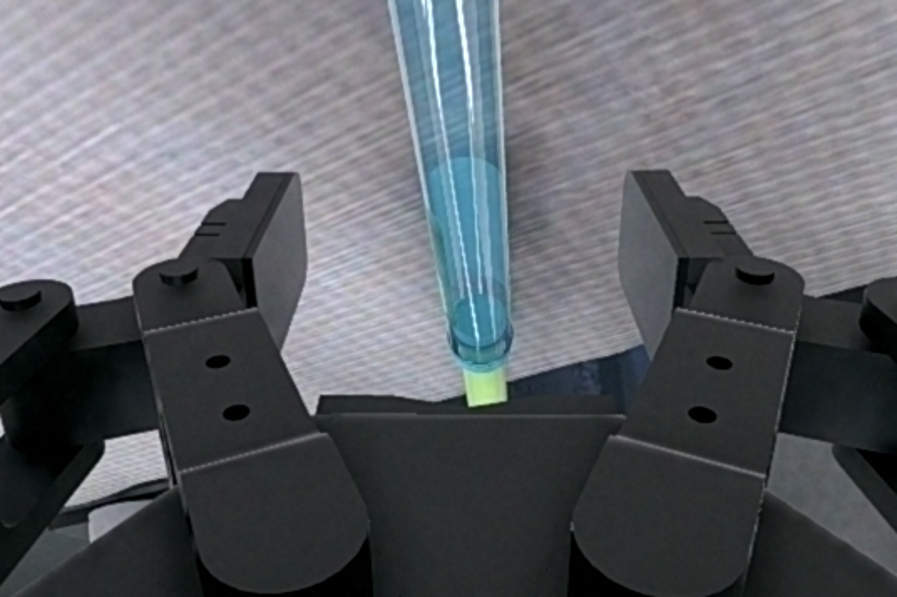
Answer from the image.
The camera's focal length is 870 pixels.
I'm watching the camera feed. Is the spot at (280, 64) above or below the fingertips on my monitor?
above
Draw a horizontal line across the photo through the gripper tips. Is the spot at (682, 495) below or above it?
below
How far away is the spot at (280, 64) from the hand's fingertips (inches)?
approximately 4.9 inches
